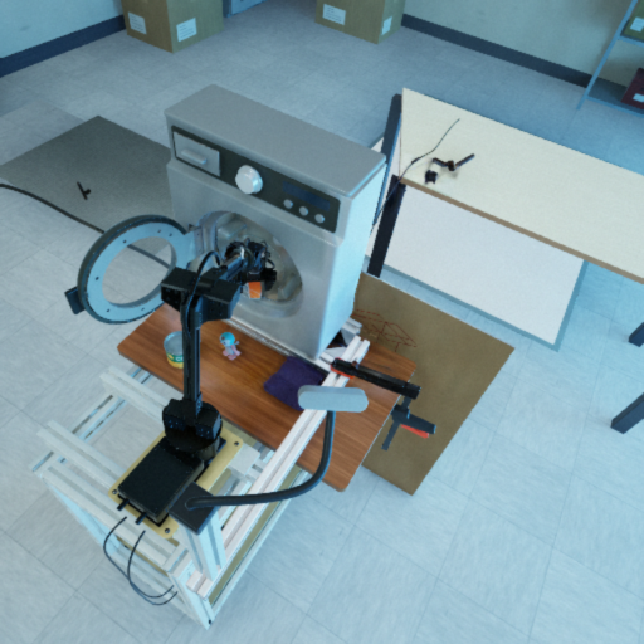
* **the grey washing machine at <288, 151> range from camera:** 83.4 cm.
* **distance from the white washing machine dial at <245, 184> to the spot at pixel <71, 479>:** 65.4 cm.
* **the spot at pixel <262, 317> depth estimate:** 111.4 cm.
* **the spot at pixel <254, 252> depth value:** 90.8 cm.
